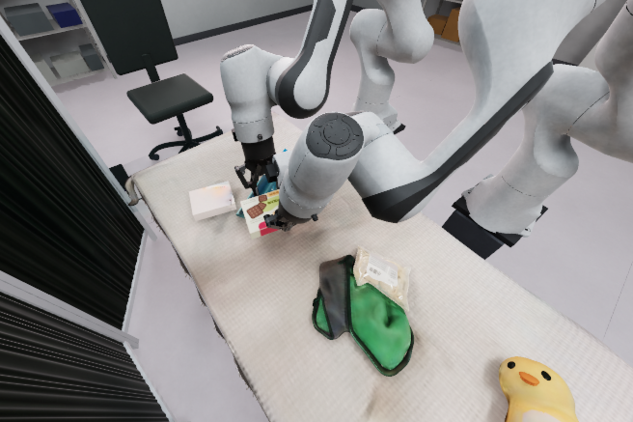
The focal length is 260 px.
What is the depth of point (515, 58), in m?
0.262
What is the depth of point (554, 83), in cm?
50.1
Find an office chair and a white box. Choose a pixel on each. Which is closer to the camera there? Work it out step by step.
Office chair: at (119, 22), depth ≈ 151.9 cm
White box: at (206, 207), depth ≈ 73.5 cm
Compare the depths: 73.5 < 151.9
Closer: white box
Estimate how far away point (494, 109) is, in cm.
28.3
